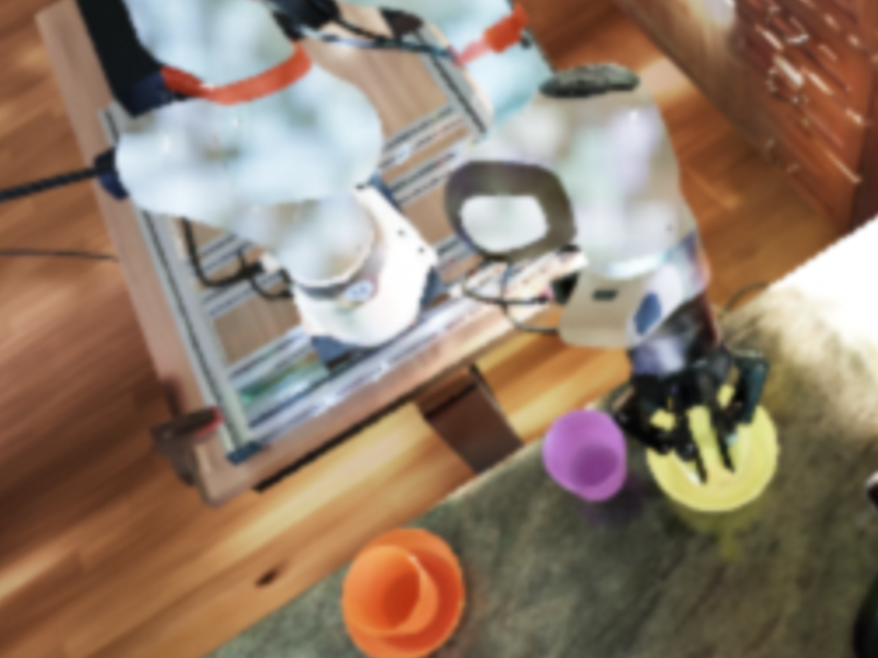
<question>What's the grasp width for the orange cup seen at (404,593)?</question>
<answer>The orange cup seen at (404,593) is approximately 3.5 inches in width.</answer>
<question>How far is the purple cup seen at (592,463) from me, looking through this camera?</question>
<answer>From where the picture was taken, the purple cup seen at (592,463) is about 37.1 inches away.</answer>
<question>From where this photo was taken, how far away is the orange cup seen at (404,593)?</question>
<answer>The image puts the orange cup seen at (404,593) at a depth of 36.3 inches.</answer>
